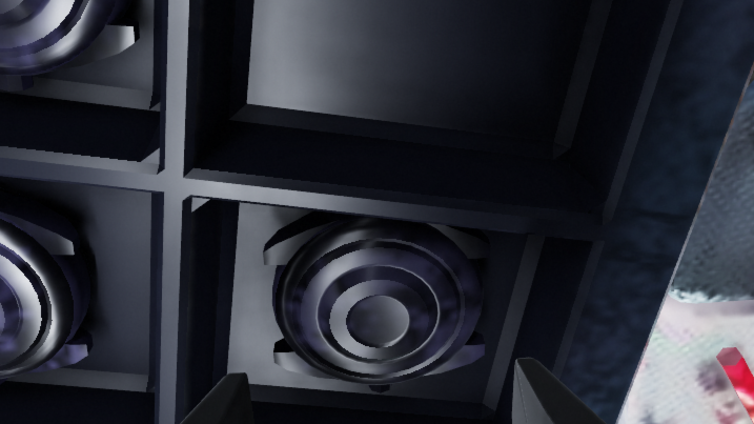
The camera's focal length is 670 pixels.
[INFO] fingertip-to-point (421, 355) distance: 0.02 meters.
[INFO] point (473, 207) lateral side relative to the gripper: Right.
